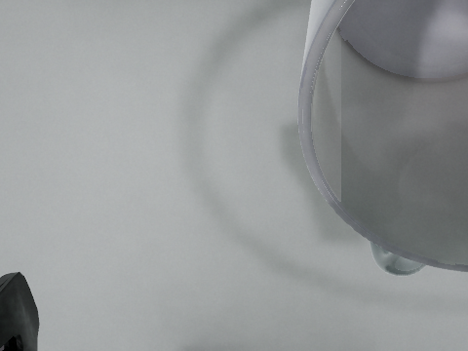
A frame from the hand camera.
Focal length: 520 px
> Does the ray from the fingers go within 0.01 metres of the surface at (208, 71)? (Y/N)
N
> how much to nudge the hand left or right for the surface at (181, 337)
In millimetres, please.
Left 47 millimetres
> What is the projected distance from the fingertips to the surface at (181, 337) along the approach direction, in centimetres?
13.7 centimetres
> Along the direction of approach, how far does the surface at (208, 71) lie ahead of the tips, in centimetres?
11.8 centimetres
